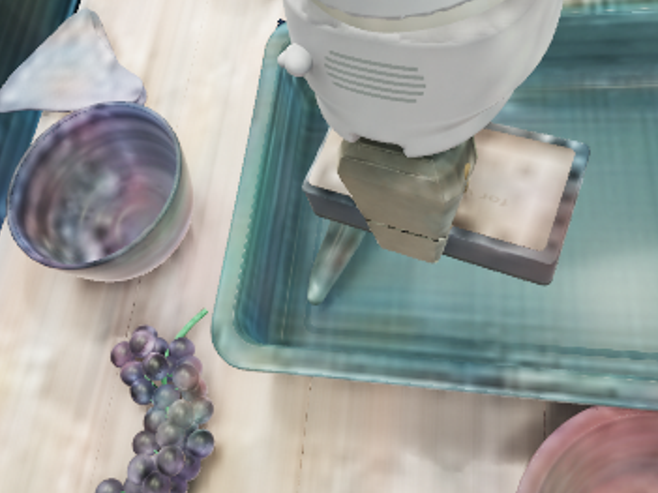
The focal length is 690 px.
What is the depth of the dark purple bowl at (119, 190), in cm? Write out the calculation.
True size ≈ 14.1 cm
Edge pixels: (7, 191), (193, 191)
Size in the image = 193 − 7 = 186 px
Distance = focal length × true size ÷ size in the image = 690 × 14.1 ÷ 186 = 52.3 cm
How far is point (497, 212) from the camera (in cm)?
31.0
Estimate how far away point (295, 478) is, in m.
0.450
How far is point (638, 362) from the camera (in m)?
0.428
